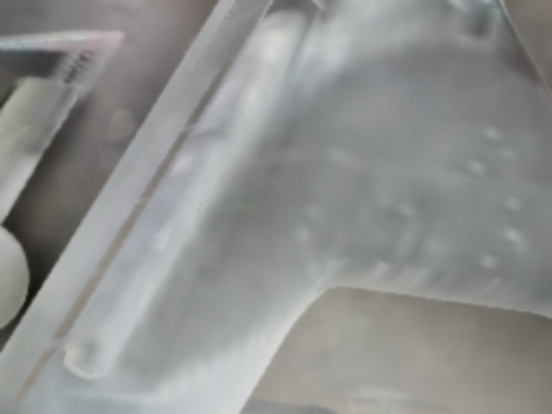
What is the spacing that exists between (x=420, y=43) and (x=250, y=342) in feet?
0.227

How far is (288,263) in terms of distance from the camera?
0.187m

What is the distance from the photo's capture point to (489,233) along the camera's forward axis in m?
0.199

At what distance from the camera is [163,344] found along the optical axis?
7.22 inches

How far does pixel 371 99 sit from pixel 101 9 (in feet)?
0.252

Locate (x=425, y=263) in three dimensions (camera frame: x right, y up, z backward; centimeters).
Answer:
(3.0, -1.1, -19.7)

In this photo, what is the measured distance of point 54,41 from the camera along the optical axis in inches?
8.70

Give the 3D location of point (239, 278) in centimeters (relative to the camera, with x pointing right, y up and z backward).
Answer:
(-0.7, -1.4, -18.5)

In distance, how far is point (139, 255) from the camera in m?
0.176

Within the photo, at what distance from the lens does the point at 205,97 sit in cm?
18.8

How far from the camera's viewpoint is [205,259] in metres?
0.183

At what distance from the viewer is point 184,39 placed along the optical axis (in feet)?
0.751

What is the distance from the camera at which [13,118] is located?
21.9 cm

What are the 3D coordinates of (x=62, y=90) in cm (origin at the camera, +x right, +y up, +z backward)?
(-5.2, 2.8, -22.0)

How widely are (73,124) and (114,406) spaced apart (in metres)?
0.074
